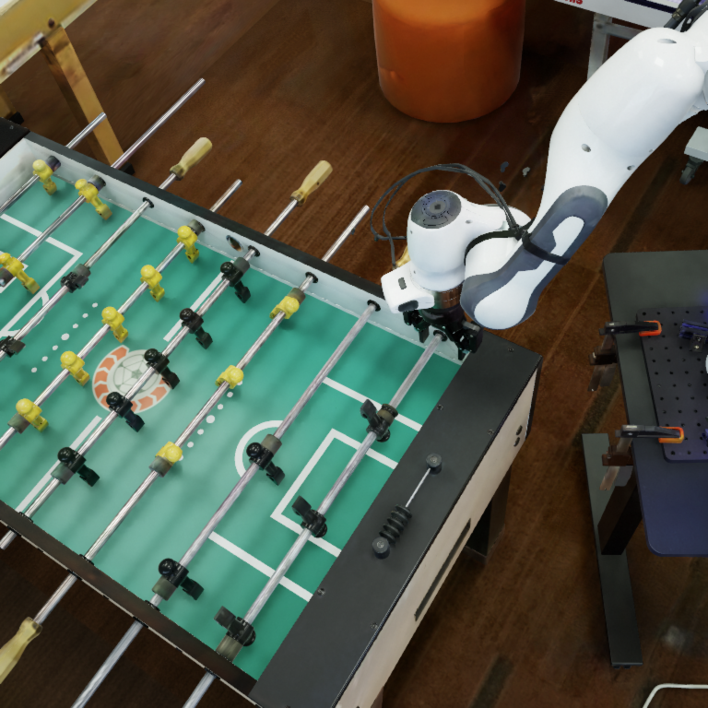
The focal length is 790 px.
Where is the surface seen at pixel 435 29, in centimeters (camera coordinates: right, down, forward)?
(27.1, -107.8, 264.0)

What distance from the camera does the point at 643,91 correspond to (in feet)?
2.72

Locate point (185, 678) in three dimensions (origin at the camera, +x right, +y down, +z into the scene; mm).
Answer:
(-426, 823, 2009)

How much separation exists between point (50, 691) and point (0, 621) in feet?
0.83

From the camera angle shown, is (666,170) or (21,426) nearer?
(21,426)

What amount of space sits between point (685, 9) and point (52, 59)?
7.268ft

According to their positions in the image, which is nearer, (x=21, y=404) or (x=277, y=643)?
(x=277, y=643)

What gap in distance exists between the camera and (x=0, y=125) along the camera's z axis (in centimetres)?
191.6

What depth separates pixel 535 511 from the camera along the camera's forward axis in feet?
7.03

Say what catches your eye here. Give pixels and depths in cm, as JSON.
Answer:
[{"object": "foosball rod", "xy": [316, 524], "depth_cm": 131.6}, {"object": "clamp", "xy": [623, 465], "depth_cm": 139.5}]

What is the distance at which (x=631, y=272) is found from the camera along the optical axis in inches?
59.81

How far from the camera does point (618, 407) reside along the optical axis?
2280mm

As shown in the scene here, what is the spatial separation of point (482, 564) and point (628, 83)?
1503mm

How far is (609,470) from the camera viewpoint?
56.44 inches

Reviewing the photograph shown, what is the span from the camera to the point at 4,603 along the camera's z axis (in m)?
2.17

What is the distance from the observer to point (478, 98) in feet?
9.46

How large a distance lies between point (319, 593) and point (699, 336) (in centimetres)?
78.6

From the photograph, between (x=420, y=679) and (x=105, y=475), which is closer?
(x=105, y=475)
